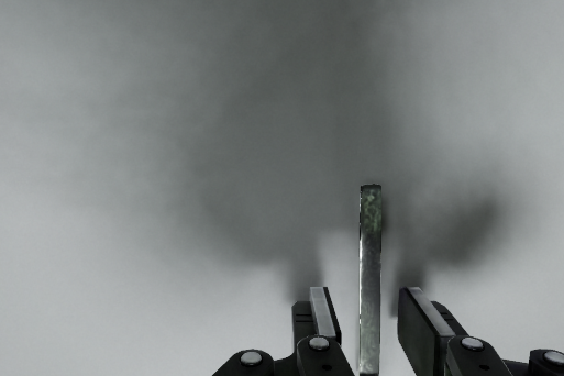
Query: Operator question: how far should I jog the arm left/right and up/down to center on the surface at (x=366, y=189)? Reply in plain English.
Result: The move is 0.2 centimeters to the right and 4.6 centimeters up.
Query: vertical distance from gripper axis to the surface at (x=369, y=269) (gripper frame)? Reply in plain English.
Result: A correction of 1.5 centimeters up.
Query: How far are you from the surface at (x=378, y=239)? Measure from the fingertips. Reply in plain English.
Result: I'd put it at 2.9 centimeters.
Query: How far must the end effector move forward until its tips are level with the surface at (x=369, y=269)? Reply in plain English.
Result: Something like 0.6 centimeters.
Query: How far away along the pointing direction is the surface at (x=366, y=189) from the gripper fingertips? Reply in plain English.
Result: Around 0.8 centimeters to go.
